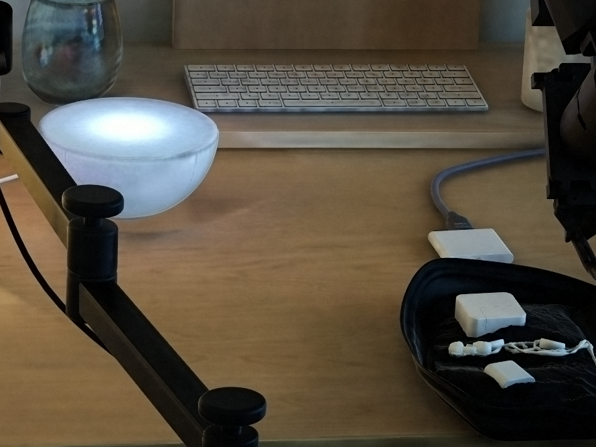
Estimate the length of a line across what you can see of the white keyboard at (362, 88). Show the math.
True span ≈ 27.5 cm
Endpoints: (187, 88), (477, 88)
Span in pixels = 477 − 187 = 290 px
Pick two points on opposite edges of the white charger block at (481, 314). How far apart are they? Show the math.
True span ≈ 5.5 cm
Endpoints: (454, 316), (525, 312)
Span in pixels = √((525 − 454)² + (316 − 312)²) = 71 px
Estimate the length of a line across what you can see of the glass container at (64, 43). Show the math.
True span ≈ 9.2 cm
Endpoints: (20, 43), (122, 43)
Span in pixels = 122 − 20 = 102 px
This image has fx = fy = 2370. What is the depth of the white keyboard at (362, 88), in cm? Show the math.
Distance = focal length × true span ÷ span in pixels = 2370 × 27.5 ÷ 290 = 224.7 cm
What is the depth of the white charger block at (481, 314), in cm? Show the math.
Distance = focal length × true span ÷ span in pixels = 2370 × 5.5 ÷ 71 = 183.6 cm
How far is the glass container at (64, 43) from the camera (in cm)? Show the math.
Distance = focal length × true span ÷ span in pixels = 2370 × 9.2 ÷ 102 = 213.8 cm
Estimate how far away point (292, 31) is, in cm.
234.0
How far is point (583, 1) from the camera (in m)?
1.514
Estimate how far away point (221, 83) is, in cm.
221.4
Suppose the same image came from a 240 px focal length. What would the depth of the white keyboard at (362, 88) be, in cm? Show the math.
Distance = focal length × true span ÷ span in pixels = 240 × 27.5 ÷ 290 = 22.8 cm
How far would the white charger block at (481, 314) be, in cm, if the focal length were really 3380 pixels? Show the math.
Distance = focal length × true span ÷ span in pixels = 3380 × 5.5 ÷ 71 = 261.8 cm
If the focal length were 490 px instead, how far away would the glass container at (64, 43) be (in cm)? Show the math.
Distance = focal length × true span ÷ span in pixels = 490 × 9.2 ÷ 102 = 44.2 cm
